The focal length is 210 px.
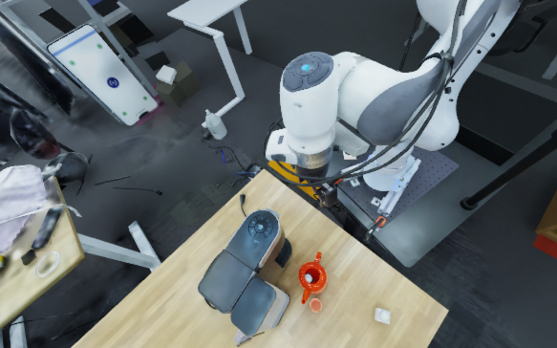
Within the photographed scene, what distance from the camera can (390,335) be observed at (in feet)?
2.257

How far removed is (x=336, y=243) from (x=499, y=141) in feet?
2.545

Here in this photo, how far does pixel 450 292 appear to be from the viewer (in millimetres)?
1306

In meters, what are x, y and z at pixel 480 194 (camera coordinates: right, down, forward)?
(0.709, 0.074, 0.764)

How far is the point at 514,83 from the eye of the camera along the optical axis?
1136 millimetres

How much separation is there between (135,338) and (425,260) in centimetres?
164.8

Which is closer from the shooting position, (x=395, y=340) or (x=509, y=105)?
(x=395, y=340)

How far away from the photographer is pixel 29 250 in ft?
3.281

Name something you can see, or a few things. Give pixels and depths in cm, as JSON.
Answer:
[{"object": "red kettle", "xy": [319, 282], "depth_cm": 72.9}, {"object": "black coffee machine", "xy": [249, 261], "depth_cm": 59.0}, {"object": "clear water tank", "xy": [239, 338], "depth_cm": 52.9}, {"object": "water tank lid", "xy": [248, 304], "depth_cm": 53.4}]

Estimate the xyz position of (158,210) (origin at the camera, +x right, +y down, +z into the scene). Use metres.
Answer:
(-1.152, 0.352, 2.012)

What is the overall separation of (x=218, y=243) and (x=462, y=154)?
1171 mm

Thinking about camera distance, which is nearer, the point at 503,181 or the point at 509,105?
the point at 503,181

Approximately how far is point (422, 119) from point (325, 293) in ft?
2.321

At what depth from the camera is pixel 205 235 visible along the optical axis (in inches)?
38.92

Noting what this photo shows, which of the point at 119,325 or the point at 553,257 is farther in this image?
the point at 553,257

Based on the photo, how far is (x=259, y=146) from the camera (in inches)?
87.33

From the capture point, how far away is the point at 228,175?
2.089 meters

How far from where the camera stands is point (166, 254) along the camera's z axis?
5.766 feet
